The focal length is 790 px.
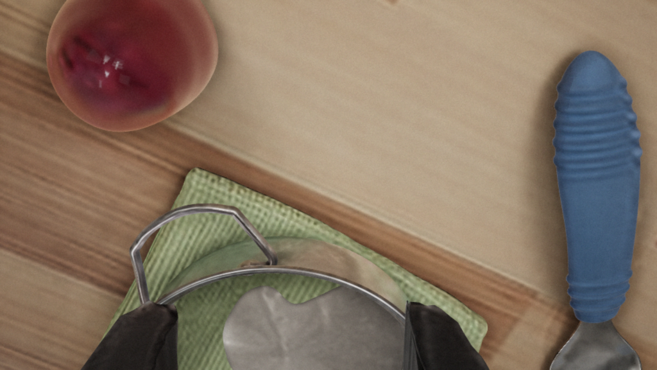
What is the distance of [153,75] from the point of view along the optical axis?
18.0cm

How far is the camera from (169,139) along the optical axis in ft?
0.756

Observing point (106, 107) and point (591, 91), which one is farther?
point (591, 91)

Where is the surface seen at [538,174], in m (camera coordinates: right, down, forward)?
(0.063, -0.003, 0.236)

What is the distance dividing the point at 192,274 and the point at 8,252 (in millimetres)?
65

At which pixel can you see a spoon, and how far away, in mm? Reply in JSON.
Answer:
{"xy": [610, 221], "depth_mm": 220}

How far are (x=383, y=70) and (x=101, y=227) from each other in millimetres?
99

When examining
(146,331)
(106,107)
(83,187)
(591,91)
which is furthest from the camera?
(83,187)

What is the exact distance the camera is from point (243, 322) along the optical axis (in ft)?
0.807

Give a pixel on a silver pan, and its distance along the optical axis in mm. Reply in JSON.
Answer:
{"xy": [350, 320], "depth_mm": 246}

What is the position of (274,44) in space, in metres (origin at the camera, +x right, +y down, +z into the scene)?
(-0.015, -0.039, 0.219)

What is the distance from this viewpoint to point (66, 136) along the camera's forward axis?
0.754 feet

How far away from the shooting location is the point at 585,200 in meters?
0.220

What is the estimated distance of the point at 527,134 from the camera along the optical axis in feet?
0.756

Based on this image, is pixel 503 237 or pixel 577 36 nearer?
pixel 577 36

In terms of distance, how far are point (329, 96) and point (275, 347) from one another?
0.083 meters

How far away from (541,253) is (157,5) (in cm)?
13.8

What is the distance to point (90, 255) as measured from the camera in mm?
246

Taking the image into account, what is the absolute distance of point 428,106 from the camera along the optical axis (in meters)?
0.227
